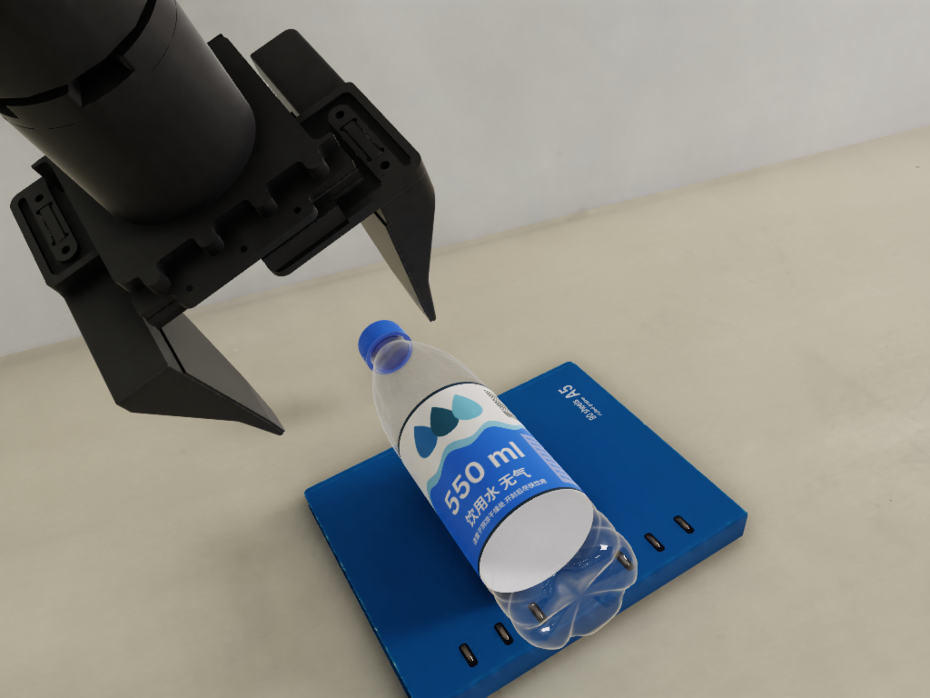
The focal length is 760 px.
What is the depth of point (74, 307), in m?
0.26
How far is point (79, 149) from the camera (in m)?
0.20
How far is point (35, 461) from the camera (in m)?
0.49
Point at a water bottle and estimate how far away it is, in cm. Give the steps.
Position in the image: (450, 433)
Opposite edges: (439, 517), (542, 446)
Size in the image = √((542 − 439)² + (517 − 446)²) = 125 px
Real size ≈ 6.0 cm
Depth = focal length × real size / size in the image = 760 × 6.0 / 125 = 36.5 cm
